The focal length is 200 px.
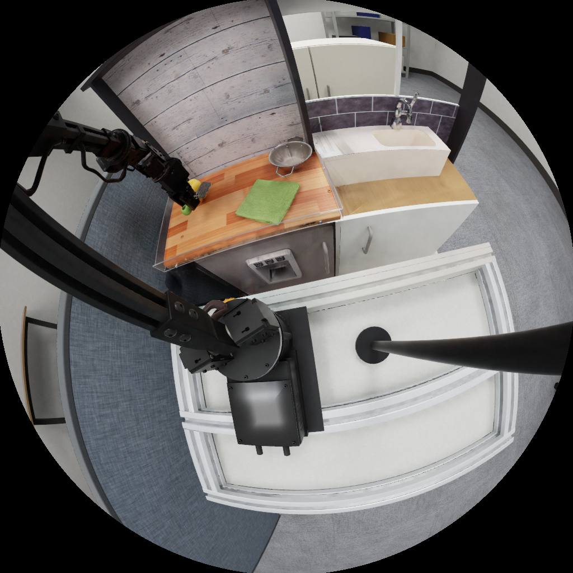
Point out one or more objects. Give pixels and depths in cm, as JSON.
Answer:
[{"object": "green cloth", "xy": [271, 207], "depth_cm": 36.0}, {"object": "silver metal wok", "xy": [280, 155], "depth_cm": 39.4}]

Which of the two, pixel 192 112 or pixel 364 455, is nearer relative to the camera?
pixel 364 455

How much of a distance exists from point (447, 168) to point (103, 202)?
88.0cm

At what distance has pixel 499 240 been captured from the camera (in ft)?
2.135

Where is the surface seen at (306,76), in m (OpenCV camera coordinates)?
(0.087, -0.915, 0.520)

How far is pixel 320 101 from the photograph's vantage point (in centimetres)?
29.7

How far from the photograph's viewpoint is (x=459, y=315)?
259mm

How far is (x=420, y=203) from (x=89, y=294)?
566 millimetres

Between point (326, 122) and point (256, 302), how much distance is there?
1.507 ft

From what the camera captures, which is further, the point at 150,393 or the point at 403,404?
the point at 150,393

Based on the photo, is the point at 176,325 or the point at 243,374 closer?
the point at 176,325

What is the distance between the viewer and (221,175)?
1.430ft

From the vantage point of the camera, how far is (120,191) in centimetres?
29.5

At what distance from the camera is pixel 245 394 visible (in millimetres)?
225

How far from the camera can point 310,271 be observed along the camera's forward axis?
627 millimetres

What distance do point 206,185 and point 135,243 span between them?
20.4cm

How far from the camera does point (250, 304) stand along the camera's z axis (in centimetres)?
16.7

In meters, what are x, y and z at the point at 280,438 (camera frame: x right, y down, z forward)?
(-0.007, 0.192, 0.200)
